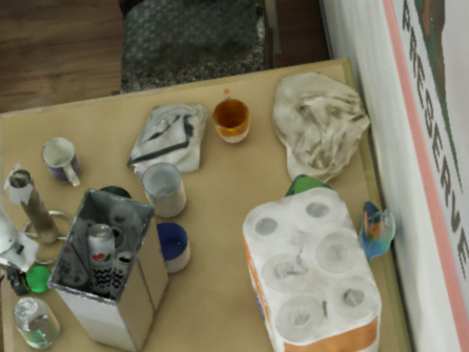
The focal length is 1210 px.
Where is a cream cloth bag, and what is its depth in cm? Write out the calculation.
Position in the image: (334, 132)
Edges: (278, 138), (365, 110)
Apparent size = √((365 − 278)² + (138 − 110)²) = 91 px
Actual size ≈ 22.2 cm
Distance from the camera = focal length × actual size / apparent size = 1210 × 22.2 / 91 = 295.2 cm
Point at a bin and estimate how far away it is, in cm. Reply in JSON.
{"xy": [136, 298], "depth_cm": 250.3}
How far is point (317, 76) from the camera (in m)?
2.892
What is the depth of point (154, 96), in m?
2.958
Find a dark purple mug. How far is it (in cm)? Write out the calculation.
Position in the image: (66, 163)
Edges: (51, 139), (74, 185)
Apparent size = √((74 − 51)² + (185 − 139)²) = 51 px
Actual size ≈ 12.1 cm
Distance from the camera = focal length × actual size / apparent size = 1210 × 12.1 / 51 = 287.1 cm
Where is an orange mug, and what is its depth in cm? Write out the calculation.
Position in the image: (231, 116)
Edges: (217, 105), (247, 134)
Apparent size = √((247 − 217)² + (134 − 105)²) = 42 px
Actual size ≈ 9.7 cm
Distance from the camera = focal length × actual size / apparent size = 1210 × 9.7 / 42 = 279.5 cm
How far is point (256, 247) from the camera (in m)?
2.444
